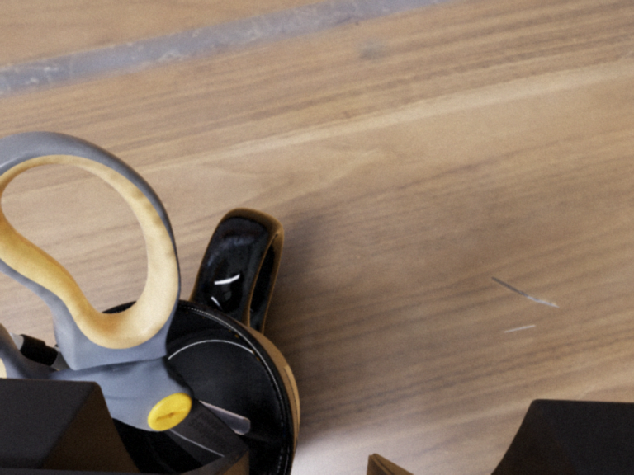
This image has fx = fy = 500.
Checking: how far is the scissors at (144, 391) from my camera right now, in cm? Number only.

16.6

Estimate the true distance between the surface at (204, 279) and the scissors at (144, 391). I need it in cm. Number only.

4.3

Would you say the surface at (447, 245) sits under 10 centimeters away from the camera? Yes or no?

no

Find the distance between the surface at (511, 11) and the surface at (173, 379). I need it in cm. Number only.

30.3

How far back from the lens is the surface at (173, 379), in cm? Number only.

17.2

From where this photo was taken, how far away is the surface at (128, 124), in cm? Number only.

30.4

